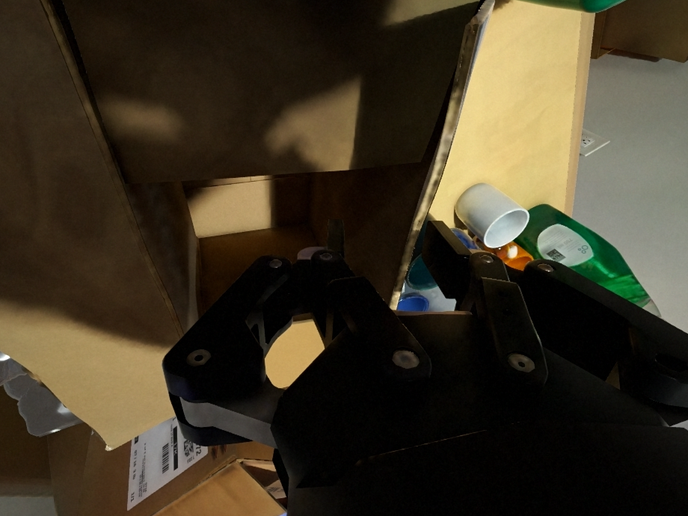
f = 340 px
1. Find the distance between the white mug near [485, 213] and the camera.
Its depth is about 51.9 centimetres.
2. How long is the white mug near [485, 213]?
Roughly 11.0 centimetres.
